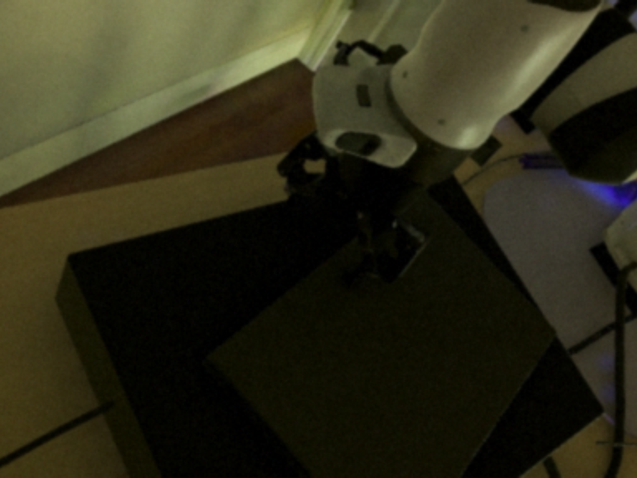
Operator: Can you tell if the surface at (490, 314) is more than 150 centimetres away from the camera?
Robot: no
Operator: Between the surface at (511, 472) and the surface at (176, 477), how far is it? Measure in cm.
Robot: approx. 33.0 centimetres
Operator: Okay, the surface at (571, 85) versus the surface at (291, 390): which one's closer to the camera?
Robot: the surface at (571, 85)
Operator: The surface at (546, 67) is how far from the camera? Measure in cm.
Robot: approx. 42.1 centimetres
Operator: Between the surface at (511, 472) and the surface at (176, 477), which is at greater depth?
Robot: the surface at (511, 472)
Operator: quick q: the surface at (452, 103) under 71 centimetres from the cam?
Robot: yes
